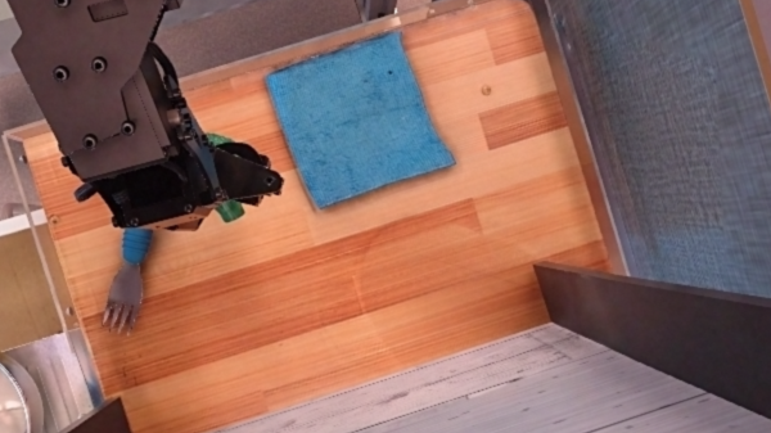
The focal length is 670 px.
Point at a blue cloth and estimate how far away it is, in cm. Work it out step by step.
Pixel: (341, 144)
Edge pixels: (337, 50), (382, 186)
Size in pixels = √((382 − 337)² + (186 − 50)²) = 143 px
Actual size ≈ 10.7 cm
Distance from the camera = focal length × actual size ÷ size in pixels = 670 × 10.7 ÷ 143 = 50.1 cm
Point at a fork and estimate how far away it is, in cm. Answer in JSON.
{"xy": [136, 244], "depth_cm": 48.3}
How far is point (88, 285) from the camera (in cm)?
49.4
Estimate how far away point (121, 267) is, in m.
0.489
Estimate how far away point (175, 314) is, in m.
0.499
